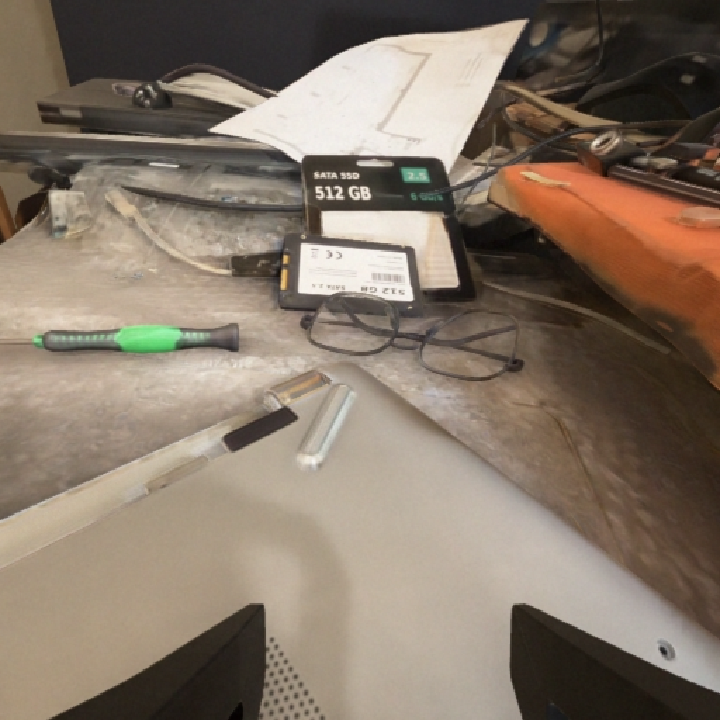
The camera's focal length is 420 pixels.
more remote of the black drive package at (378, 211) and the orange cloth at (681, 284) ... the black drive package
more remote of the spot at pixel (705, 180) and the white paper at (414, 107) ... the white paper at (414, 107)
more remote of the spot at pixel (221, 94) and the dark framed eyeglasses at (371, 331) ... the spot at pixel (221, 94)
more remote of the spot at pixel (10, 446) and the spot at pixel (96, 304) ... the spot at pixel (96, 304)
more remote of the spot at pixel (404, 130) and the spot at pixel (356, 561) ... the spot at pixel (404, 130)
